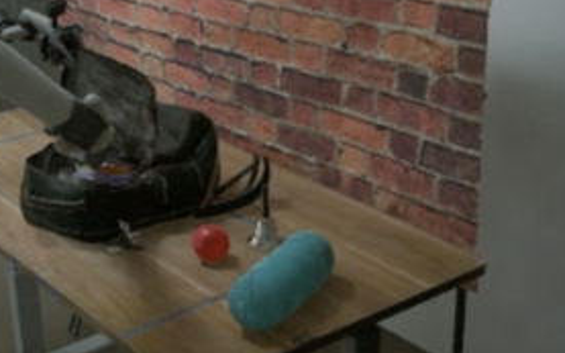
Which of point (x=274, y=47) and the silver hand bell near (x=268, y=229) is the camera farther from?
=> point (x=274, y=47)
Is the turquoise cylinder near (x=292, y=260) more distant from the camera than 80 centimeters? (yes/no)
=> yes
Camera distance of point (x=200, y=141) (centimetres)? Leave out the unit.
=> 235
distance camera point (x=392, y=162)
Use centimetres. Leave out the unit.
=> 232
Give the range difference of point (x=164, y=21) relative to point (x=96, y=205). Use centimetres. Leave out the unit.
=> 63
What distance separates point (x=470, y=88) from the camera (centimetres)? Leave out the unit.
=> 212
What's the distance to point (x=172, y=213) from the camera position (centimetres)? Leave out the unit.
=> 223
